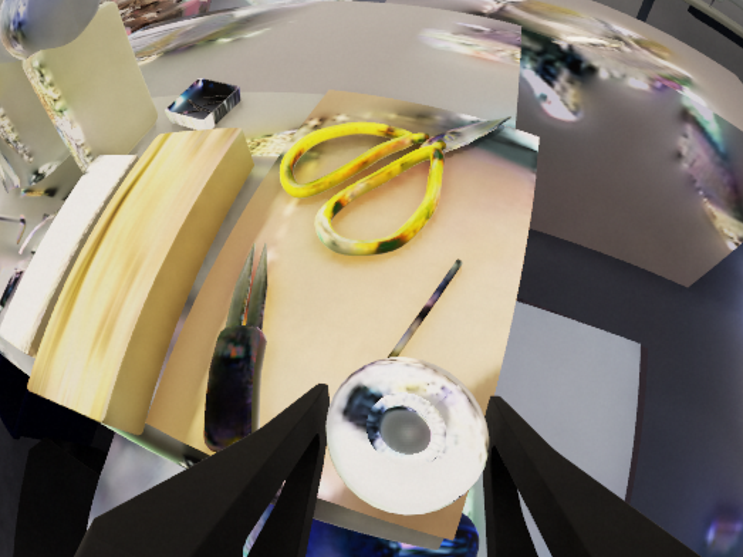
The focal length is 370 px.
The vector from the white thread spool near x=392, y=444 to the light yellow block near x=104, y=338 has a length of 5.8 in.
Of the light yellow block near x=104, y=338 and the yellow handled scissors near x=438, y=148, the more distant from the viewpoint is the yellow handled scissors.
Width-wise, the white thread spool near x=392, y=444 comes in at 1.6 in.
